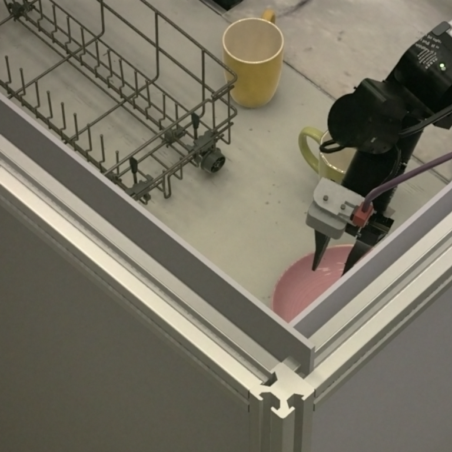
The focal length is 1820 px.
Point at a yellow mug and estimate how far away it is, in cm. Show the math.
Location: (262, 46)
Endpoints: (253, 17), (253, 107)
Size in pixels = 107 - 17 = 90 px
True size ≈ 12.0 cm
Distance from the camera = focal length * true size / size in pixels = 1820 * 12.0 / 90 = 242.7 cm
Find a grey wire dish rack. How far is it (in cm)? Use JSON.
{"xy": [217, 162], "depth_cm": 233.3}
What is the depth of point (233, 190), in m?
2.344
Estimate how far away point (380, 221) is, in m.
1.919
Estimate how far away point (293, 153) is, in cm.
238.5
